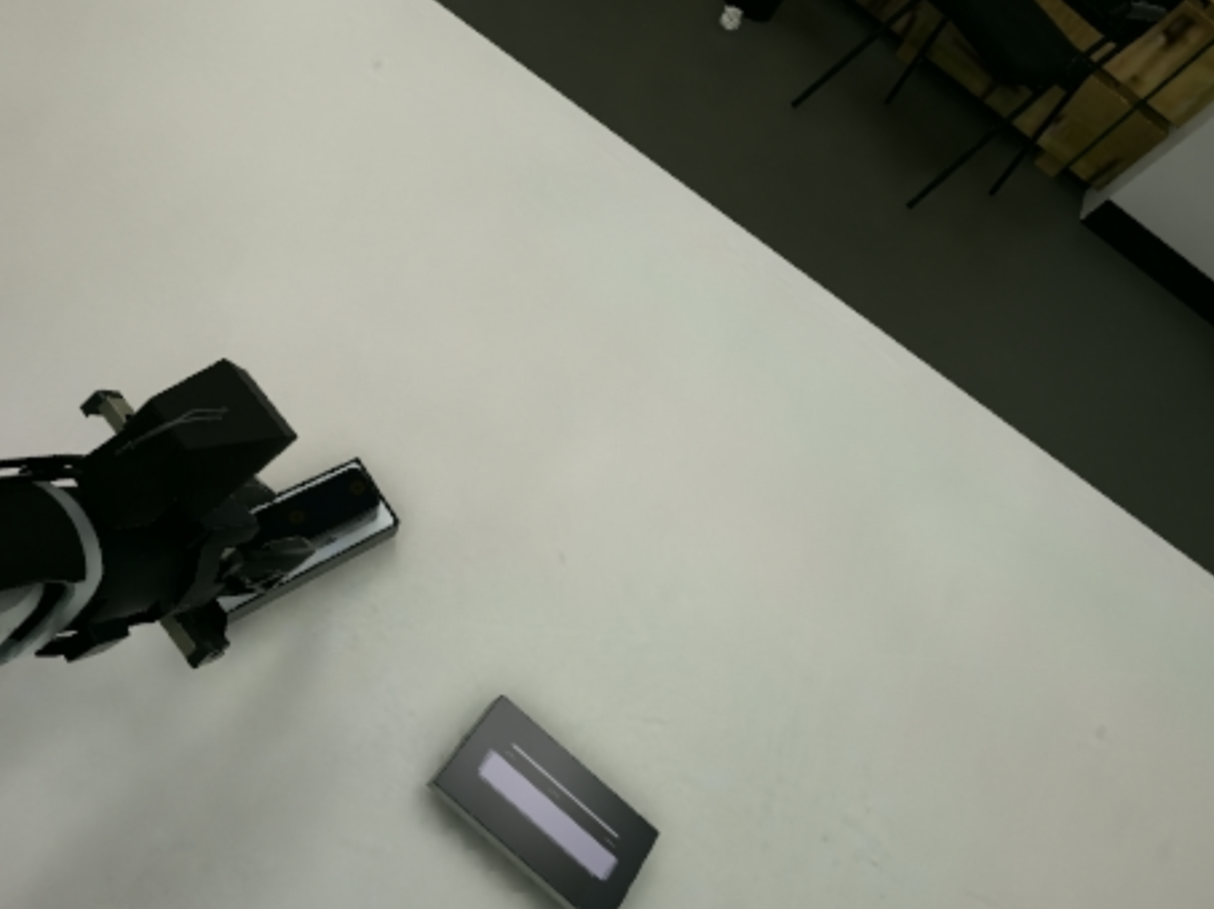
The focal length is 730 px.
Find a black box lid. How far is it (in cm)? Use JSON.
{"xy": [581, 870], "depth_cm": 36.4}
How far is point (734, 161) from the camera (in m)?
2.041
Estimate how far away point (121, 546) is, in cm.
24.0
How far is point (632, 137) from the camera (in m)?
1.920
